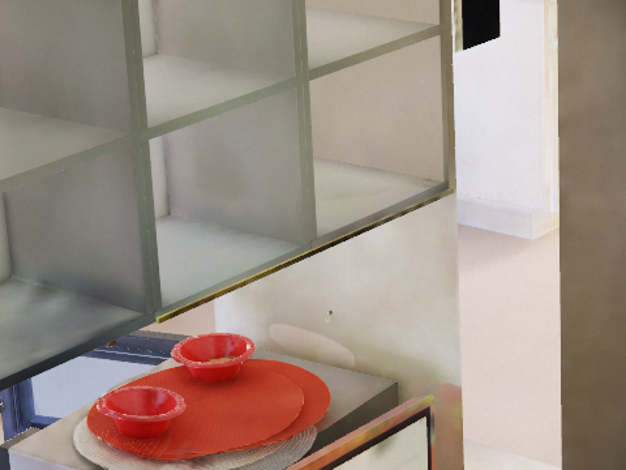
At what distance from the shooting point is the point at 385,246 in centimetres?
356.9

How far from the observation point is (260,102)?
3.14 meters

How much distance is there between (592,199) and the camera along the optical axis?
4.70 meters

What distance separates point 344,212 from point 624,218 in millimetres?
1504

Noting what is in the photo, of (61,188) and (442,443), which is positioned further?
(442,443)

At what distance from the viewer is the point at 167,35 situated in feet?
10.61

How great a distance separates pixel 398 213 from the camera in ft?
10.90

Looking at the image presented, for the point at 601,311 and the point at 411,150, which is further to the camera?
the point at 601,311

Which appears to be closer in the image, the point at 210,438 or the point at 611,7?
the point at 210,438

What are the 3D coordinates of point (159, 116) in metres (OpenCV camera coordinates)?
(-0.218, -0.168, 2.911)

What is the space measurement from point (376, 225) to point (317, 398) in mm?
399

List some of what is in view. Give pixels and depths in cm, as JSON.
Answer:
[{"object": "red place mat", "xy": [309, 389], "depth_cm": 356.8}, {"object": "red bowl", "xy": [198, 351], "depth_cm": 367.6}]

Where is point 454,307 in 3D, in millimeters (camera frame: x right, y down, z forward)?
(242, 124, 3504)

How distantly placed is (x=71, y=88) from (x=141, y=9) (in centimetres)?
36.4

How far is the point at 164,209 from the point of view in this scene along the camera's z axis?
3.34 metres

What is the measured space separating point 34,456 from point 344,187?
0.69 m

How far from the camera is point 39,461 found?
3415 millimetres

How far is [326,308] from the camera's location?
3.71 meters
